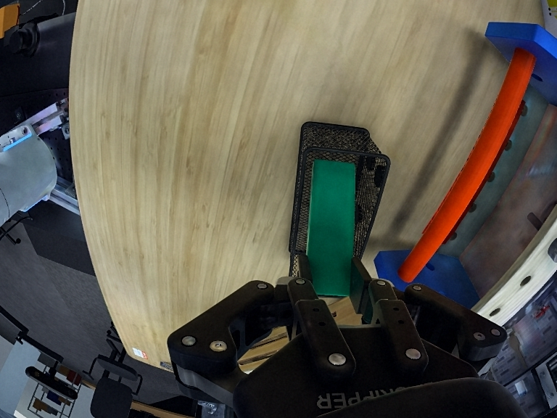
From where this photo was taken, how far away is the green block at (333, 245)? Somewhere near 6.4in.
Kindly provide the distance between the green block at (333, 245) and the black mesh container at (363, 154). Somewhere around 2.4in.
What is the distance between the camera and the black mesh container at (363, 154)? Around 6.3in.
